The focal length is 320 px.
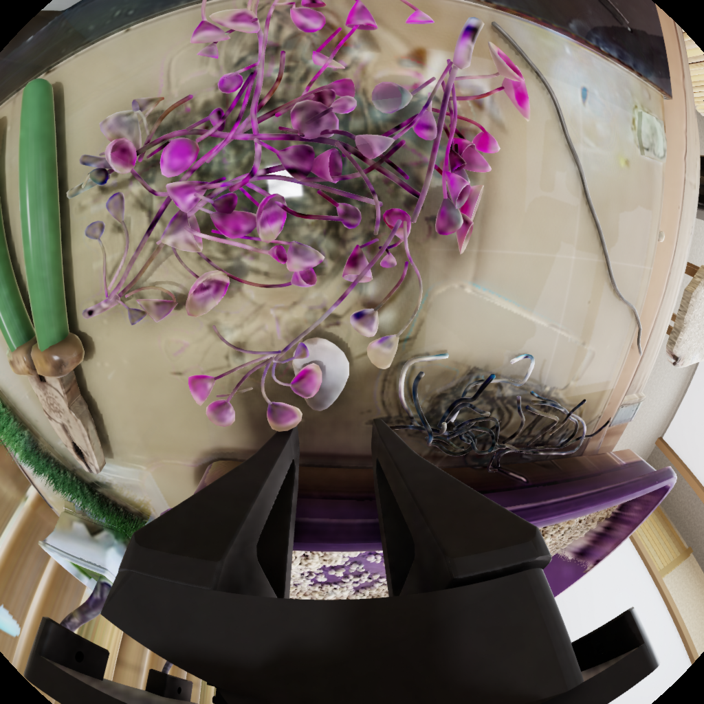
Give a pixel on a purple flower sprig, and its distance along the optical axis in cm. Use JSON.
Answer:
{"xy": [207, 295], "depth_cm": 8.4}

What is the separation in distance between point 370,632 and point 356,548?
74 millimetres

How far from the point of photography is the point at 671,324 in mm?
1097

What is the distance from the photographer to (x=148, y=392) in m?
0.118

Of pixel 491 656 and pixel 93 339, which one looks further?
pixel 93 339

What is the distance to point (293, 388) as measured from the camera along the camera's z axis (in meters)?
0.095

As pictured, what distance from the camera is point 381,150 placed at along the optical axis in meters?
0.050

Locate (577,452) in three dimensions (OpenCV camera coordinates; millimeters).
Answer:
(141, 63, 159)

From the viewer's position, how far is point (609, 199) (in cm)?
8.9

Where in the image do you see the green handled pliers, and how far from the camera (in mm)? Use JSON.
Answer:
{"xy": [56, 360], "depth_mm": 87}

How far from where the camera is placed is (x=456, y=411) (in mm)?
117

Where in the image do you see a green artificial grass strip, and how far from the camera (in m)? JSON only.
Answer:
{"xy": [49, 457], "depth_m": 0.133}

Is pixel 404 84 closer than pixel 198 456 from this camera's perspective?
Yes

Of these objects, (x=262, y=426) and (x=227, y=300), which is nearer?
(x=227, y=300)

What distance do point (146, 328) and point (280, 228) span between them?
0.235 feet

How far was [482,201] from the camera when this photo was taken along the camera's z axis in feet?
0.299

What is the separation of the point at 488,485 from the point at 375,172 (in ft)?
0.463

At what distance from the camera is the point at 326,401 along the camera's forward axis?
11.1cm

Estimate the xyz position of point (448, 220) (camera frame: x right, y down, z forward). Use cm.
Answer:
(2.4, -3.3, 7.2)

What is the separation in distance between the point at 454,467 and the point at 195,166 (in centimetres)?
16.5
